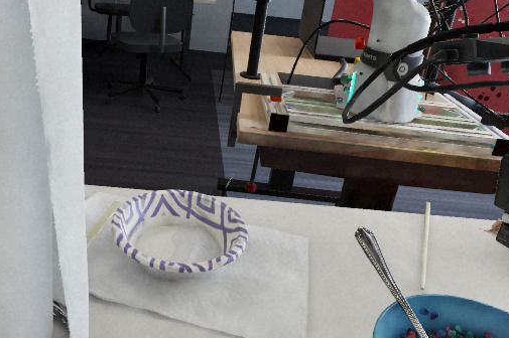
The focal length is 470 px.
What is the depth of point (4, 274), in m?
0.28
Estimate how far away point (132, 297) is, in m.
0.45
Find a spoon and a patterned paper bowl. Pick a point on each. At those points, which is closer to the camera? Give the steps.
Spoon: at (367, 243), depth ≈ 41.9 cm
Patterned paper bowl: at (129, 219), depth ≈ 53.0 cm
Compare the depths: 41.9 < 53.0
Answer: spoon
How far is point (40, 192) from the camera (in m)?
0.29
